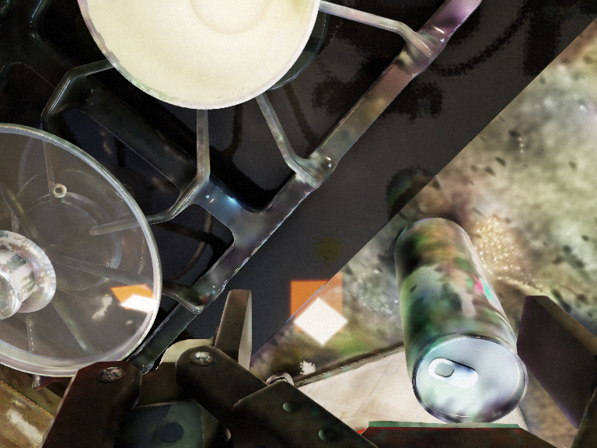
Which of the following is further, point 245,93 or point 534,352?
point 245,93

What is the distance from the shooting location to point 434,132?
34.8cm

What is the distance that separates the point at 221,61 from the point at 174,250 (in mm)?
182

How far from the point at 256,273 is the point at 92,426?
0.32 metres

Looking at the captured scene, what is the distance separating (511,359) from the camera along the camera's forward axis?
23.9 cm

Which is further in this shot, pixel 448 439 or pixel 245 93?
pixel 245 93

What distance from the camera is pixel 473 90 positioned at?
13.20 inches

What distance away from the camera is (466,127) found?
34.5 cm

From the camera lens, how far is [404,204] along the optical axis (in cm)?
37.0

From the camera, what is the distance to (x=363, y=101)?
0.32 metres

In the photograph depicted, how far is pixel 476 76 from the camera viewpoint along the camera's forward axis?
33.2 cm

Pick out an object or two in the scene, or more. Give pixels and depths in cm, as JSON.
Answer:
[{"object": "stove grate", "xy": [66, 78], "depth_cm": 31.0}, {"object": "drink can", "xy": [446, 313], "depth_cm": 25.0}]

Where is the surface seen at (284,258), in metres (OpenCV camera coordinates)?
(-0.011, 0.028, 0.398)

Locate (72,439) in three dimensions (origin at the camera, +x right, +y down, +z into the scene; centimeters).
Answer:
(-3.9, 3.8, 8.7)

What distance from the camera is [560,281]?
1.248ft

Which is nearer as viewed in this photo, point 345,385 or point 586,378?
point 586,378

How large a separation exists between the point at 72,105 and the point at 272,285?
0.648ft

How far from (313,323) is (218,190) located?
14.6 centimetres
